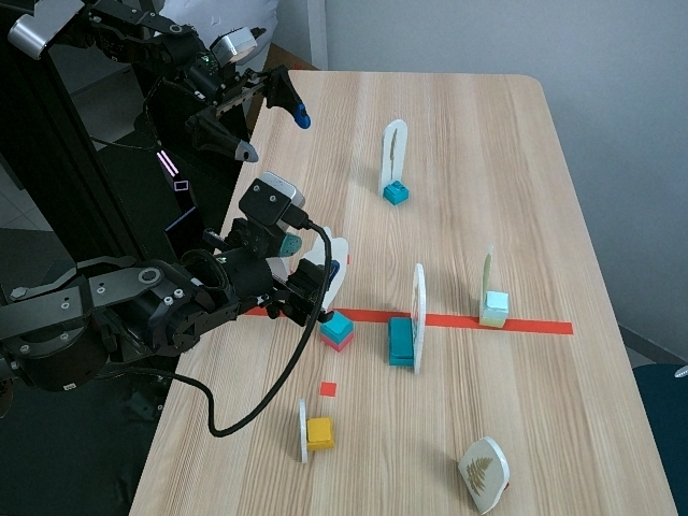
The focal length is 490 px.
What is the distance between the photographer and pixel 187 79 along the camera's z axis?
0.65 metres

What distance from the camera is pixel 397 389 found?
635mm

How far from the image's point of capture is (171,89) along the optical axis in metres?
1.75

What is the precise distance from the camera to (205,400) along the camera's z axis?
2.074 feet

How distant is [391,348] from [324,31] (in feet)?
4.02

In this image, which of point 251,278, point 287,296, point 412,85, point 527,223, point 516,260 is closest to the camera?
point 251,278

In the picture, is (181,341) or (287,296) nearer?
(181,341)

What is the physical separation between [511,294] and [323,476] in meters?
0.37

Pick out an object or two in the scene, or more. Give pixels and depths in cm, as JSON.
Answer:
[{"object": "toy", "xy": [323, 438], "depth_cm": 57.4}, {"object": "narrow brown leaf white card", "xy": [390, 162], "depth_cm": 81.4}, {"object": "fern leaf white card", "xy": [484, 488], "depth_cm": 51.6}]

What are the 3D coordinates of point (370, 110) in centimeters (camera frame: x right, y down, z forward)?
(5.5, -31.0, 103.3)

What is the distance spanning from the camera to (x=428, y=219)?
82.7cm

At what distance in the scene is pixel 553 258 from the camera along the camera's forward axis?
768 mm

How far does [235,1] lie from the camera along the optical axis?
1.45 meters

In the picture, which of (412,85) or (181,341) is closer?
(181,341)

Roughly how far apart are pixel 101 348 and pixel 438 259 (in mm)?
522

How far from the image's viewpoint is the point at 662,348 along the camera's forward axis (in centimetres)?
141.8

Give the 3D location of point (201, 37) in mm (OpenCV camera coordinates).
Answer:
(-414, -641, 1430)

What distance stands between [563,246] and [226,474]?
0.59m
